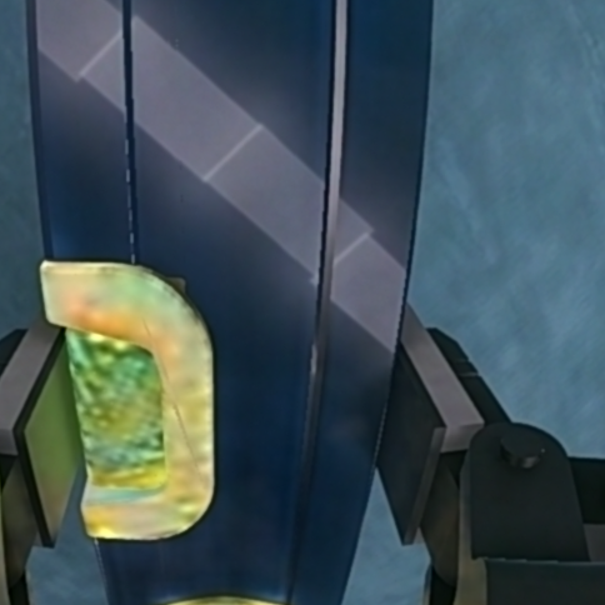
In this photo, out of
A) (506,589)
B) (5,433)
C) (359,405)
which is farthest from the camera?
(359,405)

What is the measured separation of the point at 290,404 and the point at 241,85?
45mm

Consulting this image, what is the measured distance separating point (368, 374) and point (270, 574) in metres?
0.05

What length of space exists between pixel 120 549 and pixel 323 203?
72 mm

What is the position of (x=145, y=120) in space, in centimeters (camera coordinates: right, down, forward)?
(-1.8, -2.1, 6.2)

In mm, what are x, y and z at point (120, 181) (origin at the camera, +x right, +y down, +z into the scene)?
(-21, -14, 65)

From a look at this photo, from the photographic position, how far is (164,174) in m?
0.07

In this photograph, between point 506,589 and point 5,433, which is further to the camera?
point 5,433

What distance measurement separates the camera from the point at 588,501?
0.06m

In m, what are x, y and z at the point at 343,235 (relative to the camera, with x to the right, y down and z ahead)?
(0.005, -0.008, 0.072)

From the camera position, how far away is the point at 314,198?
0.229ft

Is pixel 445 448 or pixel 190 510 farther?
pixel 190 510

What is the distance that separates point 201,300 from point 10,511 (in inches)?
1.41

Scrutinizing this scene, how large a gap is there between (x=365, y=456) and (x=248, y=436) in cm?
1.9

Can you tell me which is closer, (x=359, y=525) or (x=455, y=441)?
(x=455, y=441)

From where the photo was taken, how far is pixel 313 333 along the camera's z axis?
7.9cm

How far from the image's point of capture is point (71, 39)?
0.06 meters

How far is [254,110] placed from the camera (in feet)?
0.21

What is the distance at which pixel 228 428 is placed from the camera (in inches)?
3.35

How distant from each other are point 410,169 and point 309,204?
13 mm

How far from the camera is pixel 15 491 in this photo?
0.06 m

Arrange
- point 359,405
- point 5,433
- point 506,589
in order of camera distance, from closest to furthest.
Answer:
point 506,589 → point 5,433 → point 359,405

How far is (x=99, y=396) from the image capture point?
8.0cm
